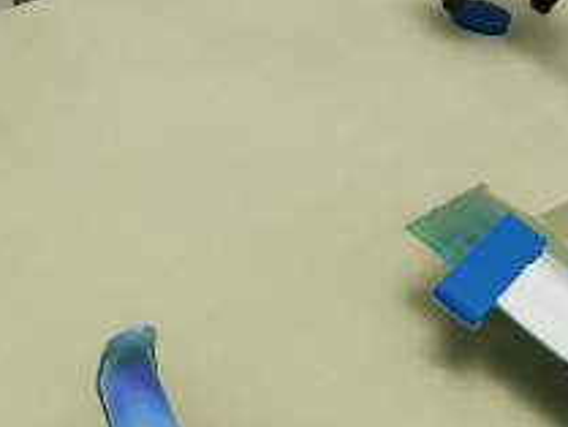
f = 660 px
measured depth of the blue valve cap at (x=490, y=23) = 35.8 cm
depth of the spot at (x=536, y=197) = 24.9 cm
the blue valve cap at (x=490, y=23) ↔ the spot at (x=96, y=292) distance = 27.1 cm
